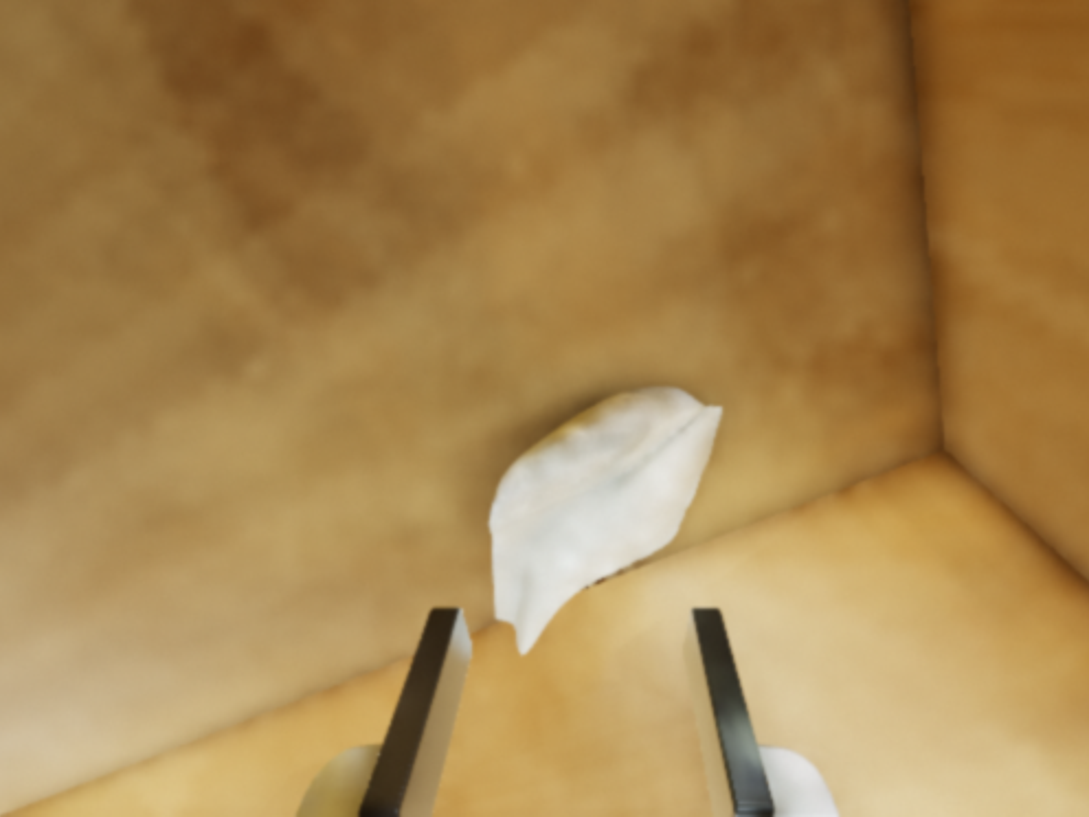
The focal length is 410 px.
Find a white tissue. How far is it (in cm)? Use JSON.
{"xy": [604, 519], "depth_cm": 12.3}
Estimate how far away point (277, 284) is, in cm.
10.4
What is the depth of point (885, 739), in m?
0.10
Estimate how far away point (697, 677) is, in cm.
9.6
